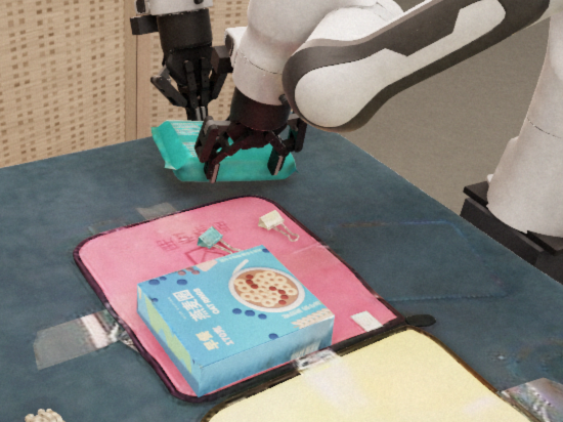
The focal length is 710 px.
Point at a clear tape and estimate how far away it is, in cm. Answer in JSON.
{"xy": [51, 343], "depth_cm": 74.2}
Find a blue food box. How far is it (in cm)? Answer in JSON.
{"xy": [192, 315], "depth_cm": 72.6}
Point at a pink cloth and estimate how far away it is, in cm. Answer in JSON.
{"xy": [155, 254], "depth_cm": 87.4}
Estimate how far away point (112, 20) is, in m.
1.47
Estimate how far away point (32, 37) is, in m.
1.34
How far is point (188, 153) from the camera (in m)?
0.95
